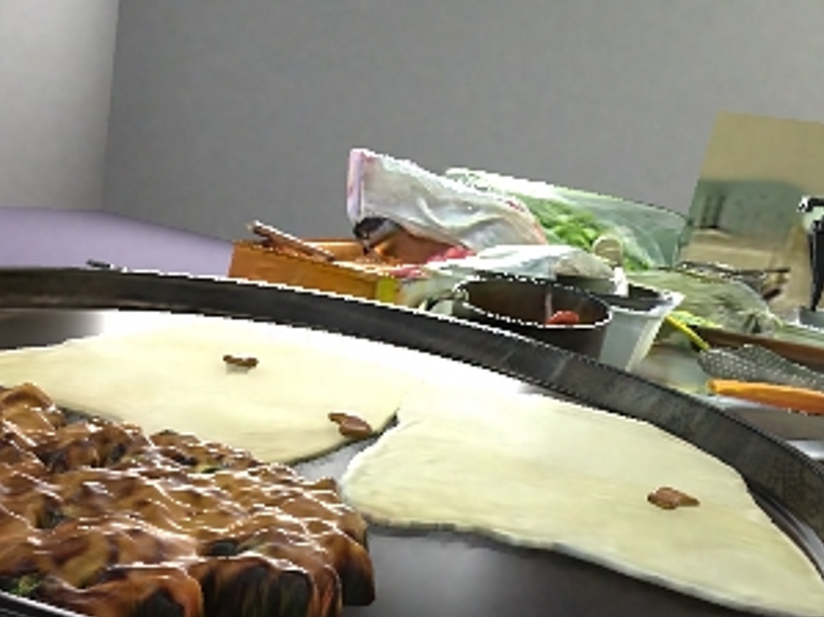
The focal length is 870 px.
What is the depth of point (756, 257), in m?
1.660
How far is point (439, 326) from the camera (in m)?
0.741
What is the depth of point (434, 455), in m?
0.462
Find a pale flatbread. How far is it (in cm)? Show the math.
Location: (602, 494)
Opposite edges: (377, 441), (787, 538)
Size in the image = sqrt((787 - 377)^2 + (538 - 441)^2) = 421 px
True size: about 20.9 cm
Depth = focal length * true size / size in the image = 870 * 20.9 / 421 = 43.2 cm
